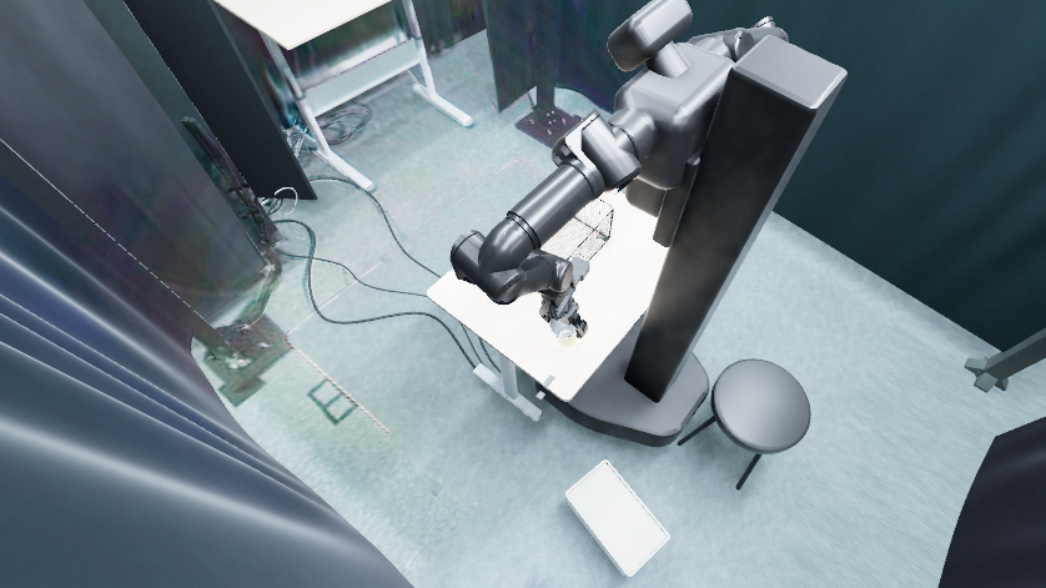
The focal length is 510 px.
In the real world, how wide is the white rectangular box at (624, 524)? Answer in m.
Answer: The breadth of the white rectangular box at (624, 524) is about 0.21 metres.
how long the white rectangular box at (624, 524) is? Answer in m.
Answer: The length of the white rectangular box at (624, 524) is about 0.35 metres.
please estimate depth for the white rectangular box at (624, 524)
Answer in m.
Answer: The white rectangular box at (624, 524) is at a depth of 1.78 metres.
